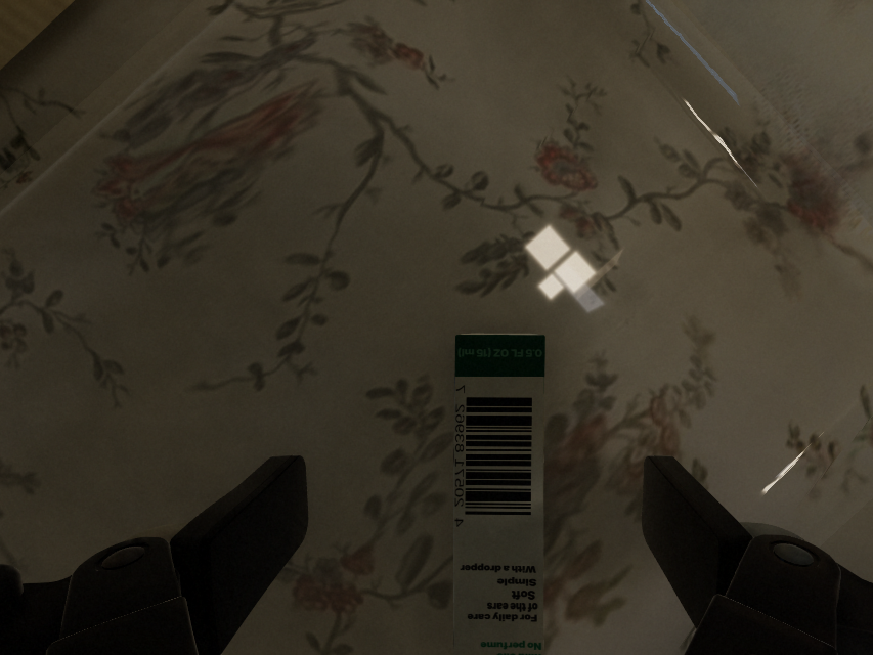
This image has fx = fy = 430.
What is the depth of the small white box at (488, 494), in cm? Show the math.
Physical size ≈ 2.2 cm
Edges: (453, 494), (543, 494)
Apparent size = 543 - 453 = 90 px
Depth = focal length · physical size / apparent size = 430 · 2.2 / 90 = 10.5 cm
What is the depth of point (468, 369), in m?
0.104
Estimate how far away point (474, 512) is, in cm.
10.4
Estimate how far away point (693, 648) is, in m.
0.043
